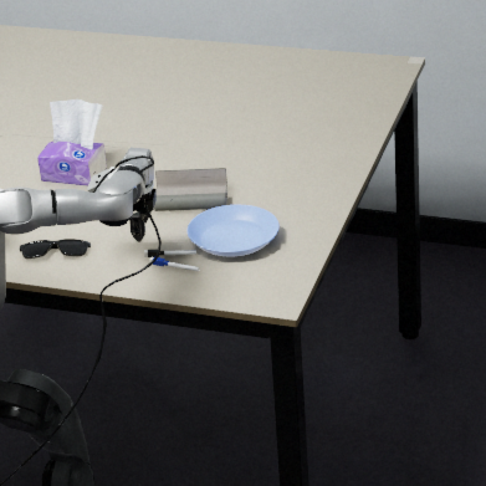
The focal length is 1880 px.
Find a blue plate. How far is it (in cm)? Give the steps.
Position in the image: (219, 226)
Edge pixels: (187, 230), (278, 230)
Apparent span = 278 - 187 = 91 px
Actual span ≈ 18.4 cm
Depth = focal length × actual span / apparent span = 1880 × 18.4 / 91 = 380.1 cm
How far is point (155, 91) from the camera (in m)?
4.45
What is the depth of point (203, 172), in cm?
399.0
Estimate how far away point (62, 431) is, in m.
3.74
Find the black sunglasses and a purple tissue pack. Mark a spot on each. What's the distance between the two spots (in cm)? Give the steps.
Black sunglasses: pixel (29, 251), depth ≈ 383.3 cm
Purple tissue pack: pixel (71, 132), depth ≈ 409.4 cm
Gap in the image plane ≈ 26.1 cm
Depth gap = 409.4 - 383.3 = 26.1 cm
Straight-line distance = √(gap in the image plane² + depth gap²) = √(26.1² + 26.1²) = 36.9 cm
